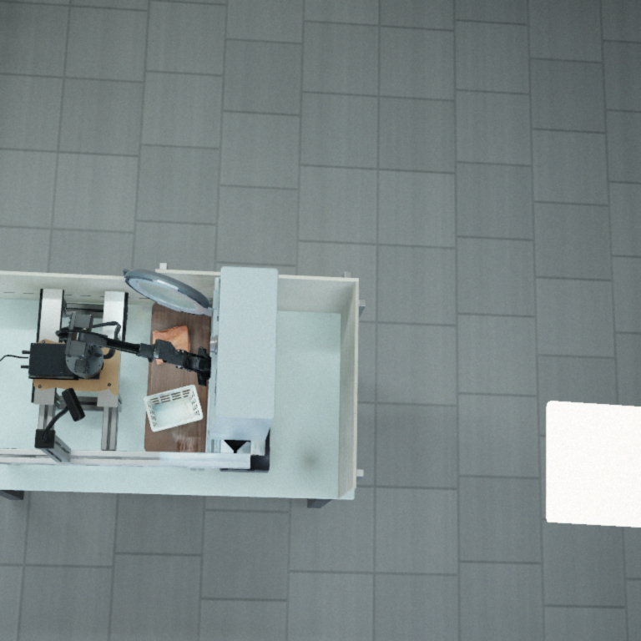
> Depth reading at the white basket @ x=176, y=410 in centimetres? Format: JSON
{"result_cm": 312}
> So how far is the white basket @ x=176, y=410 from the washing machine door @ x=159, y=290 in centimetres? Format: JSON
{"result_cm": 37}
> If I'm looking through this camera, how far away is the washing machine door @ x=159, y=290 in centimetres? Format: JSON
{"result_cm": 296}
> What's the as-the-crow-flies distance from the point at x=638, y=553 to the point at x=405, y=557 in centimetres? Format: JSON
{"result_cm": 86}
